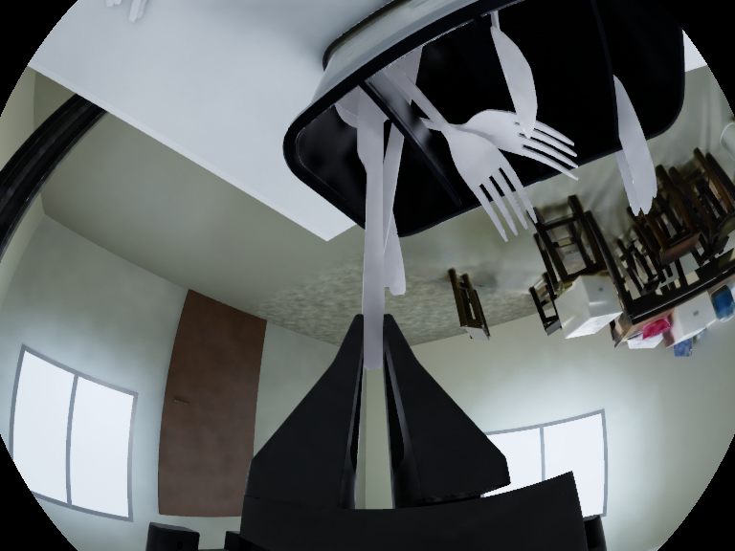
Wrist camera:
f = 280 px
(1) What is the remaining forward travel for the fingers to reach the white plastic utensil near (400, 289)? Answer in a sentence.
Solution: Depth-wise, along the approach, the white plastic utensil near (400, 289) lies in front of the fingers by 3.0 centimeters.
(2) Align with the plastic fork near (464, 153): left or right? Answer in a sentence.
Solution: To center on the plastic fork near (464, 153), the arm must translate right.
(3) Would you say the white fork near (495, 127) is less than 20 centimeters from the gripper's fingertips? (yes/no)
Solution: yes
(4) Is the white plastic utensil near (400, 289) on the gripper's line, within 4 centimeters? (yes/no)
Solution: yes
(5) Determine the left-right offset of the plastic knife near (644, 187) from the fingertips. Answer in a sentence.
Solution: The lateral move that lines the hand up with the plastic knife near (644, 187) is 12.1 centimeters to the right.
